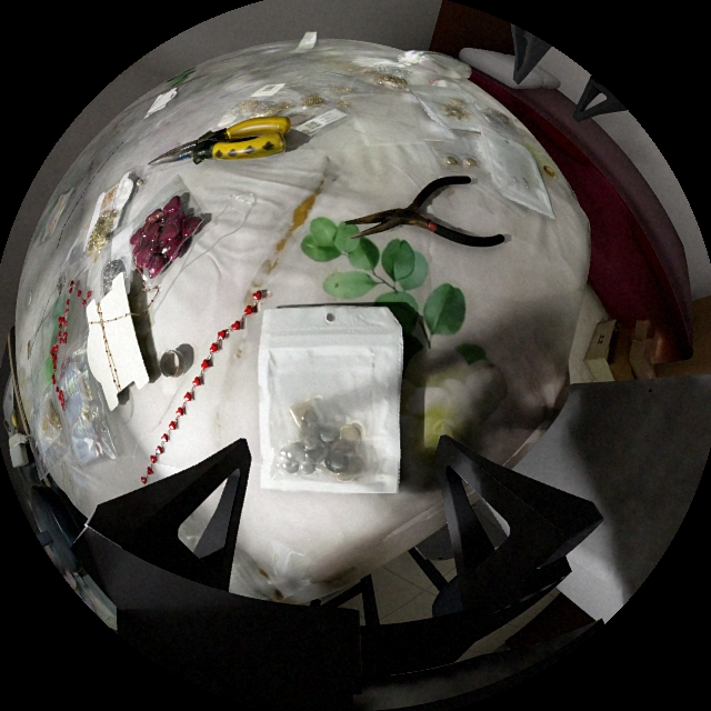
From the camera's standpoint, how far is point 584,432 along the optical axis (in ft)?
0.512

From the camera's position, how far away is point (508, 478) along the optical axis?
6.1 centimetres

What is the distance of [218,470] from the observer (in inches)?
3.00

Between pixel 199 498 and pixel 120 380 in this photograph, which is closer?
pixel 199 498

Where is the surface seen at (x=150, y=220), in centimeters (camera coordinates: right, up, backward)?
(-16.3, 10.8, -13.4)

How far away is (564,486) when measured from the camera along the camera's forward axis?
0.131 meters

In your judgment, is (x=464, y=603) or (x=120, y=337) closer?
(x=464, y=603)

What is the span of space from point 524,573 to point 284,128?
29.5cm

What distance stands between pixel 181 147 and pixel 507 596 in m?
0.352

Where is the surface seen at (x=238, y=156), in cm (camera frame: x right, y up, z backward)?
(-9.4, 16.0, -14.3)

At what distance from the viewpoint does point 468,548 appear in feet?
0.236

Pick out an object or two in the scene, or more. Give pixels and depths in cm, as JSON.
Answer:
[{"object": "white card", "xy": [112, 347], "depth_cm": 12.3}, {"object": "cardboard box", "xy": [602, 329], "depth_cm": 91.6}]

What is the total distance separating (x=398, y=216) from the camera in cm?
14.5

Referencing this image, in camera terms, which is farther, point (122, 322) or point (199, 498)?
point (122, 322)

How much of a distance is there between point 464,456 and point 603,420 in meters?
0.196

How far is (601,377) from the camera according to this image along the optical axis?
0.886 metres

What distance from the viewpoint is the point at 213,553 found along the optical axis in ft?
0.221

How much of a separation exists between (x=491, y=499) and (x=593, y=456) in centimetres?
16.8
